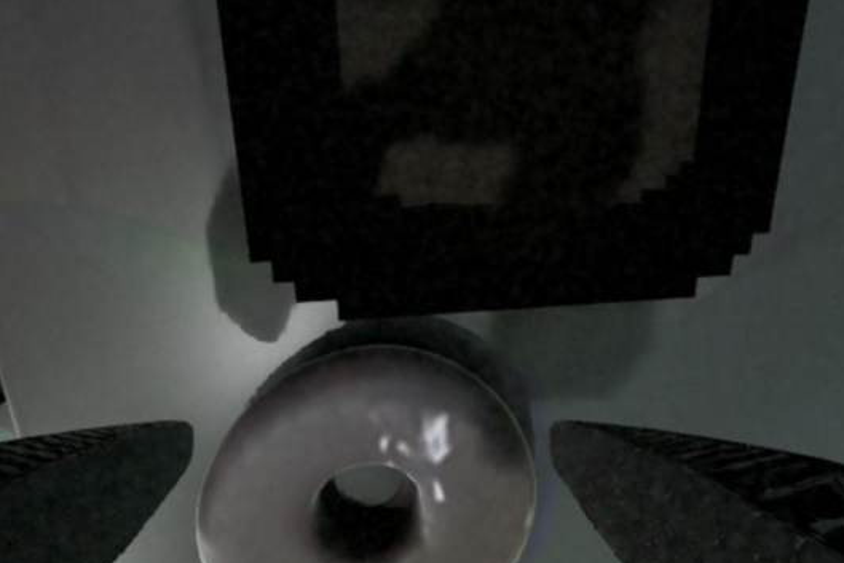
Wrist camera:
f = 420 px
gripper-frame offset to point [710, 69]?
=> 17.8cm to the right, 15.4cm up, 10.2cm forward
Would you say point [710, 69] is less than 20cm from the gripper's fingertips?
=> No
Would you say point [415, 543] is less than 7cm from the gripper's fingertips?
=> Yes
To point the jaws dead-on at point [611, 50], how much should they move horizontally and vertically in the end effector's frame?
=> 12.4cm to the right, 16.2cm up
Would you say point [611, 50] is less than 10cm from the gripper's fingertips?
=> No
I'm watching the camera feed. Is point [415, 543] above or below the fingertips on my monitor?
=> Below
